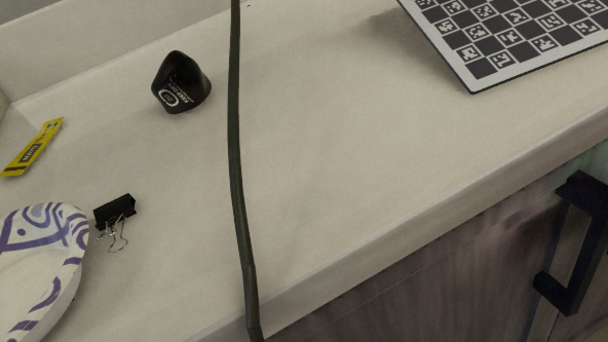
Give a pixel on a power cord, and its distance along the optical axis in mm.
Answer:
(237, 180), 235 mm

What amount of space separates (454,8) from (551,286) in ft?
1.169

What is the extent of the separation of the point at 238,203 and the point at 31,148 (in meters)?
0.373

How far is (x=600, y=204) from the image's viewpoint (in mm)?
319

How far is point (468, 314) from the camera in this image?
17.76 inches

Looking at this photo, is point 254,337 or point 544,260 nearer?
point 254,337

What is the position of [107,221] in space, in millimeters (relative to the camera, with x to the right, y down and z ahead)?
(-165, 42, 312)

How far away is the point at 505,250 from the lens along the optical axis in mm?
391

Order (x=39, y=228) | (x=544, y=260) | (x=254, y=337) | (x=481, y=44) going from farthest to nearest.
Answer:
1. (x=544, y=260)
2. (x=481, y=44)
3. (x=39, y=228)
4. (x=254, y=337)

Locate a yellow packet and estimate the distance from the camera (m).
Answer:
(47, 134), 0.480 m

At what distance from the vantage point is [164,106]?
0.424 meters

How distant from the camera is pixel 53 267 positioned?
0.298 meters

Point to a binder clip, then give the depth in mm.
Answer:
(106, 220), 316 mm

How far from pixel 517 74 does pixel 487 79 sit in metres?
0.024

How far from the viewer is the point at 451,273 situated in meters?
0.369

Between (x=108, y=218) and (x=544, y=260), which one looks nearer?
(x=108, y=218)

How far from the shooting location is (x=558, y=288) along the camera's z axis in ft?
1.474

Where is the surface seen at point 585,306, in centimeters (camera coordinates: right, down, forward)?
(52.3, 25.2, 67.2)

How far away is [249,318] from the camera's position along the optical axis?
0.690 feet

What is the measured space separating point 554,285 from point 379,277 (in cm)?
29.9
